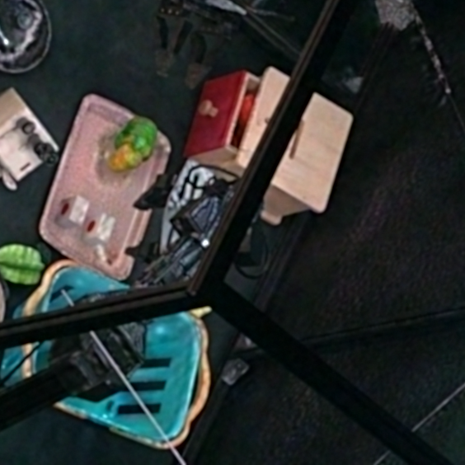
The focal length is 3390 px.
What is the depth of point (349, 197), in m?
4.569
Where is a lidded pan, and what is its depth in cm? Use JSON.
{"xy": [0, 31], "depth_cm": 432.1}
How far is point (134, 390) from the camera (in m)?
4.412
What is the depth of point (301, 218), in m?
4.605
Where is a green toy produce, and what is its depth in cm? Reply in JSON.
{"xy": [14, 262], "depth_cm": 428.3}
